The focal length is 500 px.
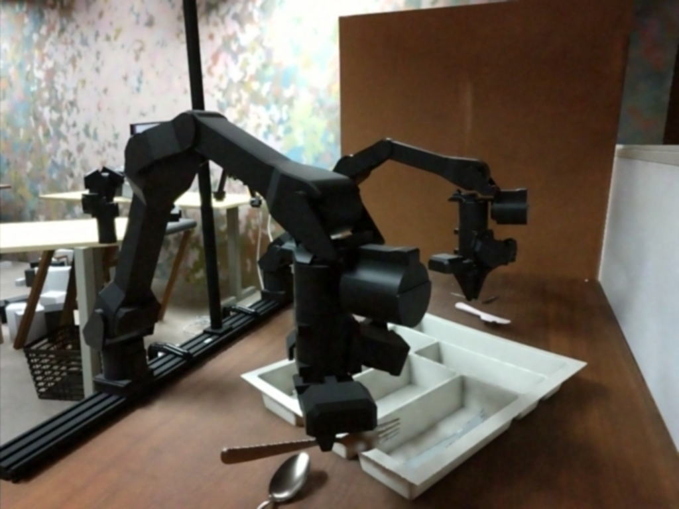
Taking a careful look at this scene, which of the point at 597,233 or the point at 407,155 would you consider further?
the point at 597,233

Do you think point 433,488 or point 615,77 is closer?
point 433,488

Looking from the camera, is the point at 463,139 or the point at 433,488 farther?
the point at 463,139

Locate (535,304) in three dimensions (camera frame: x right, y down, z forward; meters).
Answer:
(0.488, 0.125, 1.242)

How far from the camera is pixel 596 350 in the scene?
96.5cm

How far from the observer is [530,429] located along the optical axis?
0.697 m

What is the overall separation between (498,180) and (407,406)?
1008mm

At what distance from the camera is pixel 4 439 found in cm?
193.3

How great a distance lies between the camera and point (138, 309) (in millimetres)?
695

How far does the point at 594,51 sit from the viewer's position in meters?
1.322

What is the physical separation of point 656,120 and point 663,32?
210mm

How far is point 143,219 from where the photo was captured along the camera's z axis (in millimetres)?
625

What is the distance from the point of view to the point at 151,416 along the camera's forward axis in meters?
0.725

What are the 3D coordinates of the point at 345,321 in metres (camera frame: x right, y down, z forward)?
(0.006, 0.064, 0.473)

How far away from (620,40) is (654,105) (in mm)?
218

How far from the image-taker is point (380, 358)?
1.597ft

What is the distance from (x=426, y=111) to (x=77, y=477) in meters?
1.298
